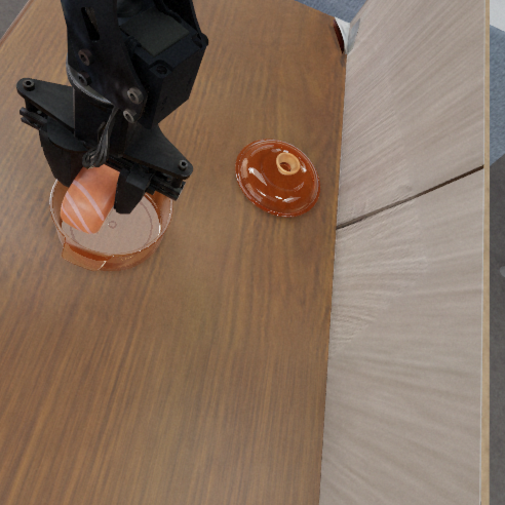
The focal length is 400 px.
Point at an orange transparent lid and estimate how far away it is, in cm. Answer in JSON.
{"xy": [260, 171], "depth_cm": 36.8}
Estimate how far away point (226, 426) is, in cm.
28.2
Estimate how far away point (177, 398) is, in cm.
28.1
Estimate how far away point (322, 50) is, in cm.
50.2
